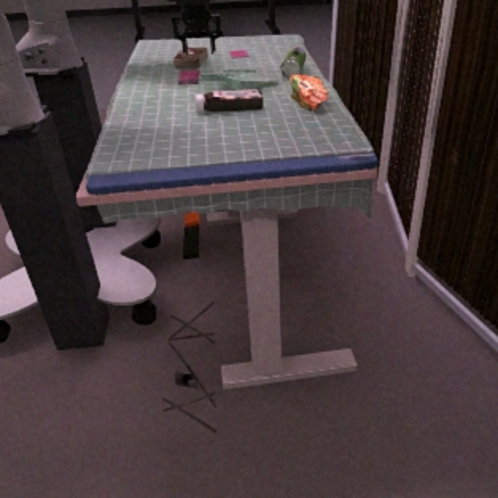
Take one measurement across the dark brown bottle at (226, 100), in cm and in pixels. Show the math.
True span ≈ 14.1 cm
Opposite edges: (203, 102), (262, 99)
Span in pixels = √((262 − 203)² + (102 − 99)²) = 59 px
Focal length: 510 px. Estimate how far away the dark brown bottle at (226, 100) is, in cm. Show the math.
Distance from the camera = focal length × true span / span in pixels = 510 × 14.1 / 59 = 121.9 cm
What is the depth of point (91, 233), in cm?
187.4
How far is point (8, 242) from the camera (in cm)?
183.4
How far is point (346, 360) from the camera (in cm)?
146.7
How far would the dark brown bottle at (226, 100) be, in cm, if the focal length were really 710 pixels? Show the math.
Distance from the camera = focal length × true span / span in pixels = 710 × 14.1 / 59 = 169.7 cm
